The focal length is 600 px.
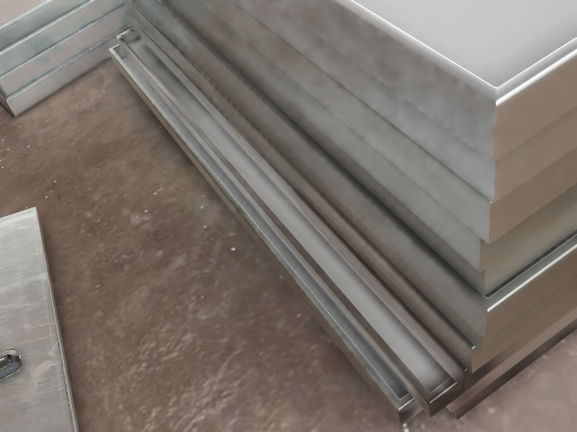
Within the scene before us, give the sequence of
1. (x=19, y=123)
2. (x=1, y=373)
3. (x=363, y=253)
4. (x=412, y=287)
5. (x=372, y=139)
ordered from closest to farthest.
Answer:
(x=372, y=139)
(x=412, y=287)
(x=363, y=253)
(x=1, y=373)
(x=19, y=123)

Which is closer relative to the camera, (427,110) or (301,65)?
(427,110)

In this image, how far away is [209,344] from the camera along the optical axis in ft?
1.844

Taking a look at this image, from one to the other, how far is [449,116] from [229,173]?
1.216 ft

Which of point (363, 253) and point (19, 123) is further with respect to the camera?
point (19, 123)

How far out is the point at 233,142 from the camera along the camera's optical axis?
632mm

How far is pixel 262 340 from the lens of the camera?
55.3cm

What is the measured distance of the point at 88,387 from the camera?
561 mm

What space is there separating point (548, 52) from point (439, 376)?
0.251 meters

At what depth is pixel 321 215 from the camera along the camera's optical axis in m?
0.485

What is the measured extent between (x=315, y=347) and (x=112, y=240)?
0.278 metres

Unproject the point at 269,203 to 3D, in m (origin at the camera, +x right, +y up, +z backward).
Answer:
(-0.018, 0.012, -0.566)

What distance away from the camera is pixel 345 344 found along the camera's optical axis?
1.510 feet

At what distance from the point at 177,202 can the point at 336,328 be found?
296mm

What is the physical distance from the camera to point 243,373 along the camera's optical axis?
53.6 cm

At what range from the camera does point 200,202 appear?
682 mm

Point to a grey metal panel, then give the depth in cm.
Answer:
[539,283], 32.4 cm

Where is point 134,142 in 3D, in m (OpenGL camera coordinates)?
(-0.202, 0.096, -0.780)
